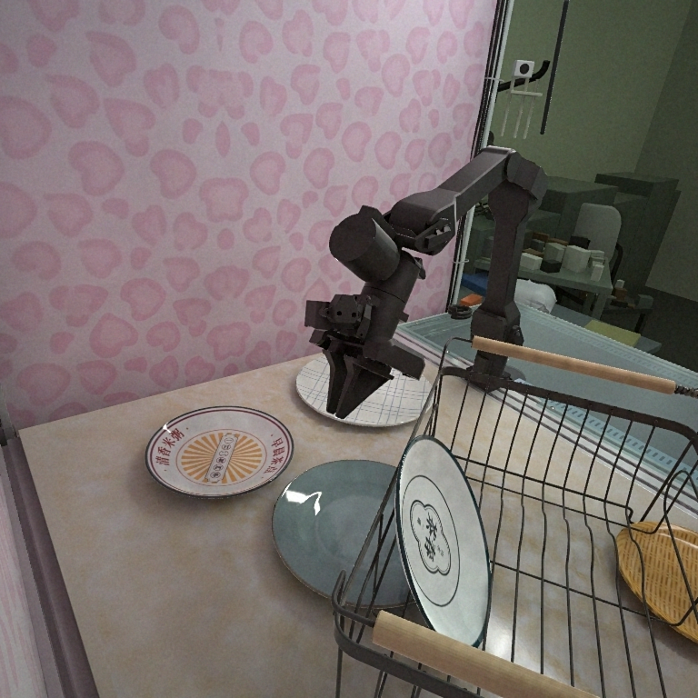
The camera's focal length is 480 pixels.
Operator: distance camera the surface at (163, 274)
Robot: Approx. 31.8 inches
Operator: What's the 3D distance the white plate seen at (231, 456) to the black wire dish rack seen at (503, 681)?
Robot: Approx. 19.6 inches
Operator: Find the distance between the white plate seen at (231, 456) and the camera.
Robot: Approx. 27.0 inches
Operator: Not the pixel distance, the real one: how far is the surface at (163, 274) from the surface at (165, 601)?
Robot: Approx. 20.0 inches
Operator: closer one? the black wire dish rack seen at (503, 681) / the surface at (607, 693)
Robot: The black wire dish rack seen at (503, 681)
